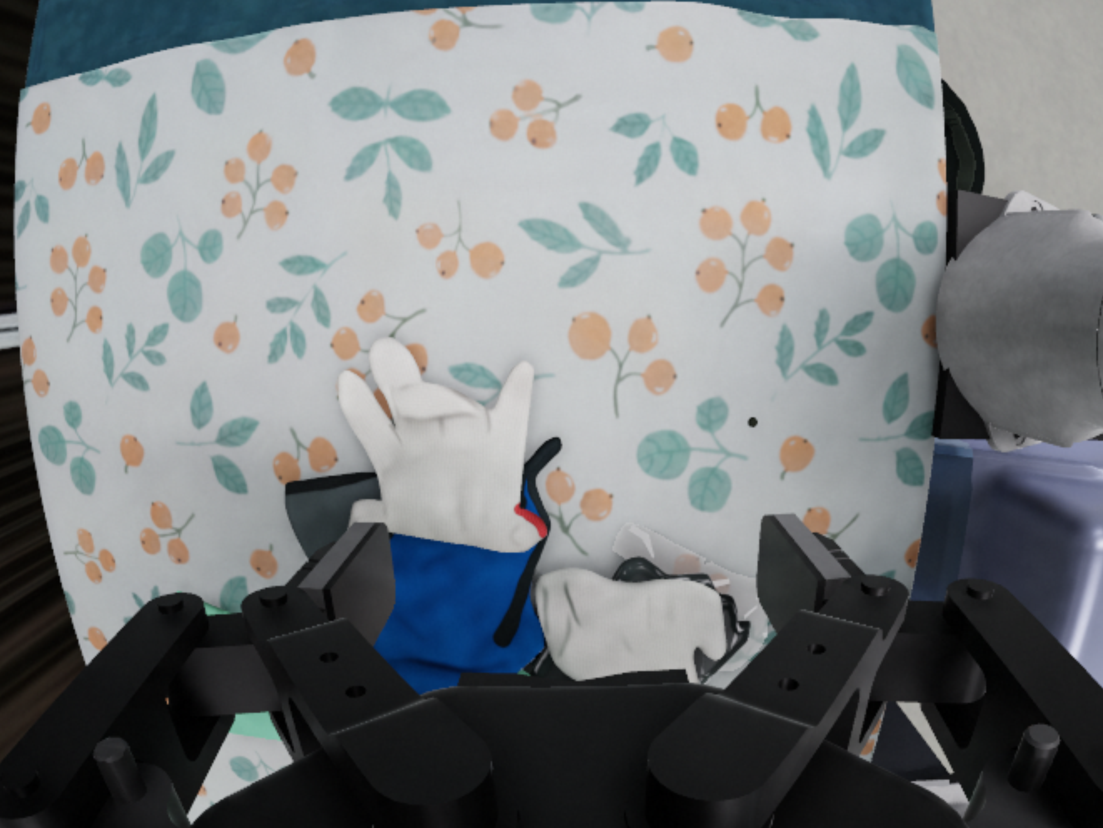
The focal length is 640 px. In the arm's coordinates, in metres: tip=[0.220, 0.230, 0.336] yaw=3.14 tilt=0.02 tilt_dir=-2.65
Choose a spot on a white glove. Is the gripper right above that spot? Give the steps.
White glove: at (474, 446)
Spot straight below the gripper: (569, 387)
Error right in the picture ≈ -0.059 m
Error up in the picture ≈ -0.034 m
Picture right, in the arm's axes = (cos(yaw), sin(yaw)) = (cos(3.14), sin(3.14)) = (-1.000, 0.002)
Picture up, in the arm's axes = (-sin(yaw), cos(yaw)) = (-0.002, -1.000)
Move = error right · picture right + error up · picture up = -0.059 · (-1.000, 0.002) + (-0.034) · (-0.002, -1.000) = (0.059, 0.034) m
Target = tip + move = (0.220, 0.230) + (0.059, 0.034) = (0.279, 0.264) m
Distance to move = √(0.059² + 0.034²) = 0.068 m
Lined up (within 0.02 m)? 0.068 ≥ 0.02, so no
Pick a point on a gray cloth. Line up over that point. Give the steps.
Gray cloth: at (322, 506)
Spot straight below the gripper: (569, 387)
Error right in the picture ≈ -0.166 m
Error up in the picture ≈ -0.075 m
Picture right, in the arm's axes = (cos(yaw), sin(yaw)) = (cos(3.14), sin(3.14)) = (-1.000, 0.002)
Picture up, in the arm's axes = (-sin(yaw), cos(yaw)) = (-0.002, -1.000)
Move = error right · picture right + error up · picture up = -0.166 · (-1.000, 0.002) + (-0.075) · (-0.002, -1.000) = (0.166, 0.075) m
Target = tip + move = (0.220, 0.230) + (0.166, 0.075) = (0.386, 0.305) m
Distance to move = √(0.166² + 0.075²) = 0.182 m
Lined up to begin with (within 0.02 m)? 0.182 ≥ 0.02, so no
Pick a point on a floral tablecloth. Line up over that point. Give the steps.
Floral tablecloth: at (184, 182)
Spot straight below the gripper: (569, 387)
Error right in the picture ≈ -0.259 m
Error up in the picture ≈ 0.149 m
Picture right, in the arm's axes = (cos(yaw), sin(yaw)) = (cos(3.14), sin(3.14)) = (-1.000, 0.002)
Picture up, in the arm's axes = (-sin(yaw), cos(yaw)) = (-0.002, -1.000)
Move = error right · picture right + error up · picture up = -0.259 · (-1.000, 0.002) + 0.149 · (-0.002, -1.000) = (0.259, -0.150) m
Target = tip + move = (0.220, 0.230) + (0.259, -0.150) = (0.479, 0.080) m
Distance to move = √(0.259² + (-0.150)²) = 0.299 m
Lined up to begin with (within 0.02 m)? 0.299 ≥ 0.02, so no
